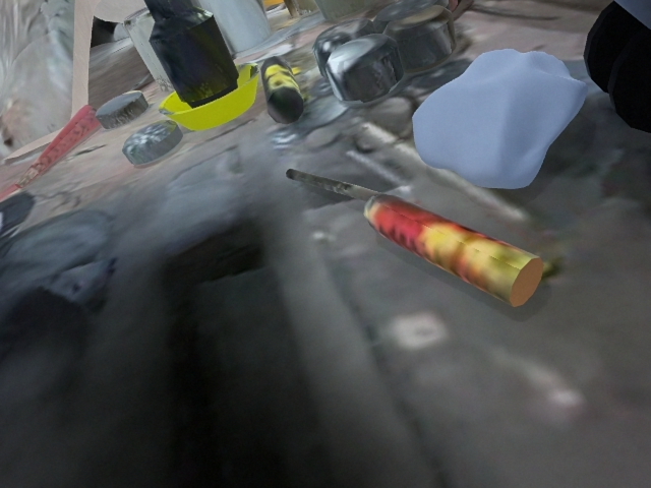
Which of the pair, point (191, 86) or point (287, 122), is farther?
point (191, 86)

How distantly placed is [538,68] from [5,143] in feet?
1.707

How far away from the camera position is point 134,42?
46.9 centimetres

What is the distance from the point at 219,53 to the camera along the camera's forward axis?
34.8 cm

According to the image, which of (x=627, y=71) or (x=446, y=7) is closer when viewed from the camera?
(x=627, y=71)

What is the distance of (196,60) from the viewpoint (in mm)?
339

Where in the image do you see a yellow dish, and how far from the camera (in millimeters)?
(199,115), 348 millimeters

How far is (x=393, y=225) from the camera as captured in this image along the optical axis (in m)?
0.179

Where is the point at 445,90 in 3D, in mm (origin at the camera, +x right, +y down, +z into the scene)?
(54, -69, 206)

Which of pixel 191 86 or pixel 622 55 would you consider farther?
pixel 191 86

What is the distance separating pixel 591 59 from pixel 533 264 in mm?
120

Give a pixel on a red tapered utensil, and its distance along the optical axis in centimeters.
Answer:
[82, 117], 46.9 centimeters

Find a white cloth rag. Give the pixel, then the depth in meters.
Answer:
(520,122), 0.183 meters

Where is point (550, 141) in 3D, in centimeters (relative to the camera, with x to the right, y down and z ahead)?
(9.2, -4.2, 18.7)

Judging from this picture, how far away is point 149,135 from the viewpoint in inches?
14.09

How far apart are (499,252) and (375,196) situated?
6.1 cm

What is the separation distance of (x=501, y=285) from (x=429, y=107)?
0.101 m

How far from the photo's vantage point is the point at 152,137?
0.352 metres

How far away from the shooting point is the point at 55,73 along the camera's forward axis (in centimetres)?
47.4

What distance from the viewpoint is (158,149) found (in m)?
0.350
